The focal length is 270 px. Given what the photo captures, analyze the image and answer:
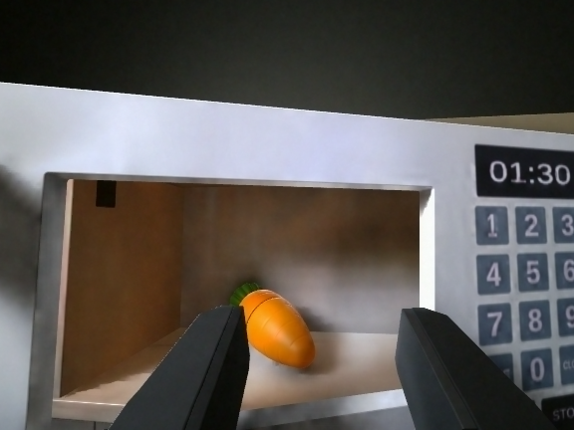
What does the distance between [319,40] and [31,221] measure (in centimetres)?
180.7

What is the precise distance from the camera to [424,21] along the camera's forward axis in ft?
4.69

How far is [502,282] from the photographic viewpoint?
0.09 metres

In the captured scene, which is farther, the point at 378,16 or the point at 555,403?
the point at 378,16

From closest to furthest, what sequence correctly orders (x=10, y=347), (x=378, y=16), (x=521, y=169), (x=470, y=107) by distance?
(x=10, y=347) → (x=521, y=169) → (x=470, y=107) → (x=378, y=16)

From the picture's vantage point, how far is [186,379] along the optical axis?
59mm

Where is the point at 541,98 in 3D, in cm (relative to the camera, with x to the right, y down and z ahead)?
(135.8, -62.1, 127.5)

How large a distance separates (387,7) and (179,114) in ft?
6.29

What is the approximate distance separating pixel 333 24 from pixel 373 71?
37.3cm

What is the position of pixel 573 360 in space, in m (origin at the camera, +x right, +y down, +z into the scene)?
(0.115, 0.058, 0.095)

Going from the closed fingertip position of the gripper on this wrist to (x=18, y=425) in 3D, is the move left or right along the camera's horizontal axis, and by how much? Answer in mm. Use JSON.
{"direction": "left", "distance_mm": 80}

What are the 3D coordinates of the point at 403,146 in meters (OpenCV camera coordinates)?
(0.043, -0.025, 0.093)

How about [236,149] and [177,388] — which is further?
[236,149]

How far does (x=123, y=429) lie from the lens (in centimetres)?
5.1

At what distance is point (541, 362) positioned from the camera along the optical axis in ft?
0.30

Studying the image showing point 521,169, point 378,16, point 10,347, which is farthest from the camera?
point 378,16

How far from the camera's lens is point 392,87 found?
1.44 meters

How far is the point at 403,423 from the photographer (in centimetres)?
8.6

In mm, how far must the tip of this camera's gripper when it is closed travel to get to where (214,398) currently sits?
38

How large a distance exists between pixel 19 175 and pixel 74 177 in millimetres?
11

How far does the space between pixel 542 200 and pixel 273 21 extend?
6.260 feet

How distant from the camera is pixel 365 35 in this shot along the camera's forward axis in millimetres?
1491

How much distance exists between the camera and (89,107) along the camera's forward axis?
8.3 centimetres

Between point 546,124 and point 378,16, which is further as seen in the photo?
point 378,16

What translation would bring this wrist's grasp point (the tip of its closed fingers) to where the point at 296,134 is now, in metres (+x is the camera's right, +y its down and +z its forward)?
(-0.008, -0.064, 0.005)

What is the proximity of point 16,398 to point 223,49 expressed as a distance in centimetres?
192.3

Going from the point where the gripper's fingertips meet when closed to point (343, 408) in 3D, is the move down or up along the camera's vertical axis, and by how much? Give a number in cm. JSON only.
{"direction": "down", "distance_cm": 2.7}
